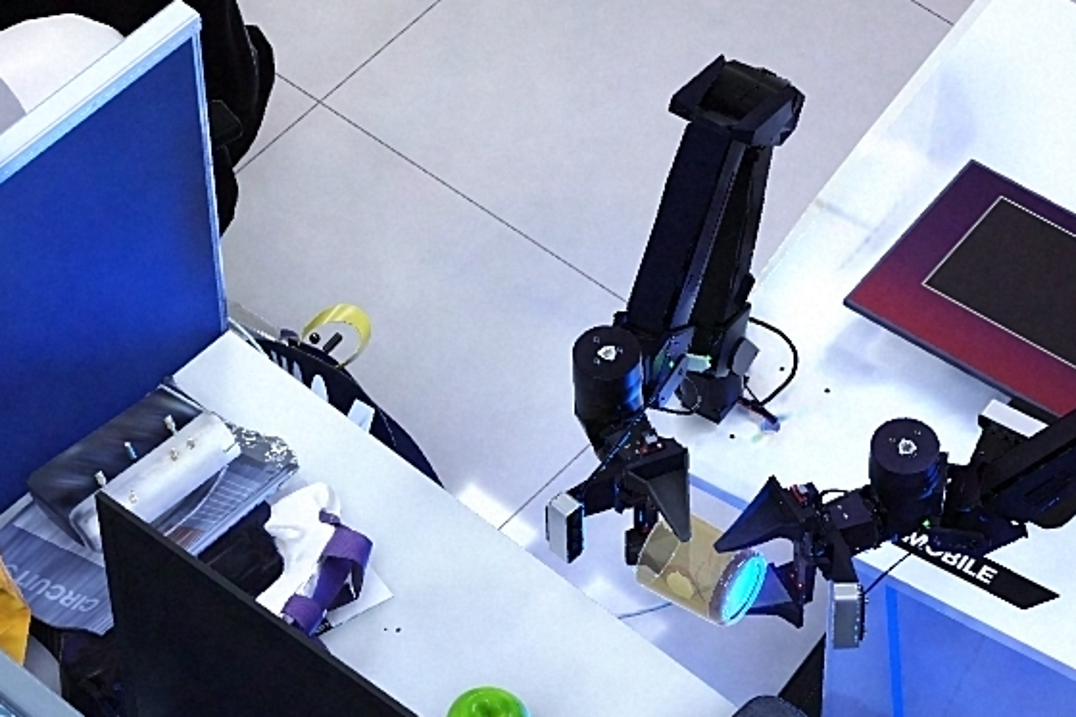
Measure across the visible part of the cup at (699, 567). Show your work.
True size ~ 11.2 cm
Endpoints: (647, 538), (753, 597)
Size in pixels = sqrt((753 - 647)**2 + (597 - 538)**2) = 121 px
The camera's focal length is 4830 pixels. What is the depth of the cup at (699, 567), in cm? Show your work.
Distance = focal length * true size / size in pixels = 4830 * 11.2 / 121 = 447.1 cm
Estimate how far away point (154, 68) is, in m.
4.36
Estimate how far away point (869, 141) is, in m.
4.84
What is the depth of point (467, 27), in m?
5.95
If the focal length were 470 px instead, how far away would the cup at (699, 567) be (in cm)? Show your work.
Distance = focal length * true size / size in pixels = 470 * 11.2 / 121 = 43.5 cm
